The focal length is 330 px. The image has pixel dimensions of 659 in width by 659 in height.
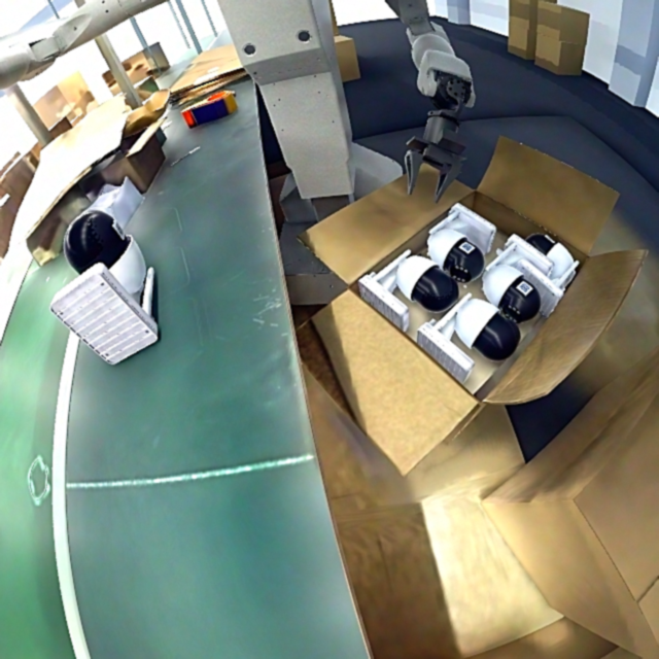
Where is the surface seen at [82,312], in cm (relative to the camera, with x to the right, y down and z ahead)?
(-33.4, -2.3, 35.6)

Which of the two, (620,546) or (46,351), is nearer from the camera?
(620,546)

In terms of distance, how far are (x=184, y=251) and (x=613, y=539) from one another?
851 mm

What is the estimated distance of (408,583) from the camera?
2.545ft

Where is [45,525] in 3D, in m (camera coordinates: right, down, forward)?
(-0.458, 0.317, 0.317)

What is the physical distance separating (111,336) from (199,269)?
0.177 m

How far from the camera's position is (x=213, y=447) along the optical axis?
13.56 inches

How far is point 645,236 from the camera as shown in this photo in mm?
1172

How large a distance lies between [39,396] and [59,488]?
20.8 centimetres

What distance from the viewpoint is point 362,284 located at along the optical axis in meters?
0.774

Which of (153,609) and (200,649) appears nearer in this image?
(200,649)

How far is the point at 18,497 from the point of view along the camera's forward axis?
348mm

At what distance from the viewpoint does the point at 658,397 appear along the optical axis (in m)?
0.359

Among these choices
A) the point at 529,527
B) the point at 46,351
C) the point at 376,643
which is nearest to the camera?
the point at 46,351

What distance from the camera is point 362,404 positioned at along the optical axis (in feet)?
2.067

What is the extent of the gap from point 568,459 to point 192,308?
792 mm

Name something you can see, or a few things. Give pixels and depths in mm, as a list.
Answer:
- small multicolored block (202, 109): 818 mm

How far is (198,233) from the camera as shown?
547 mm
